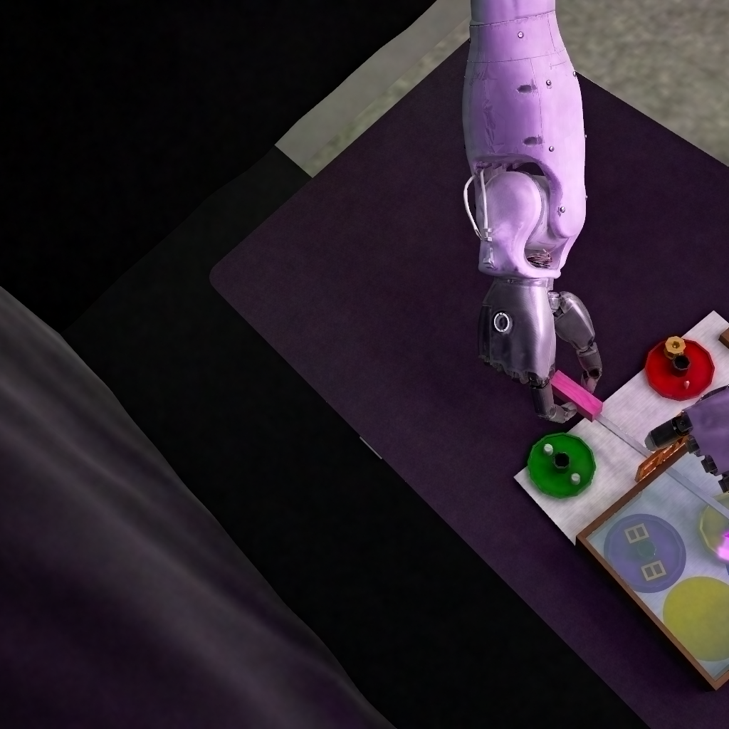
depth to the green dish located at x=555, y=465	37.1 in.
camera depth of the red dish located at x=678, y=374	38.1 in.
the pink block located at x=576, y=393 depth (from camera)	36.8 in.
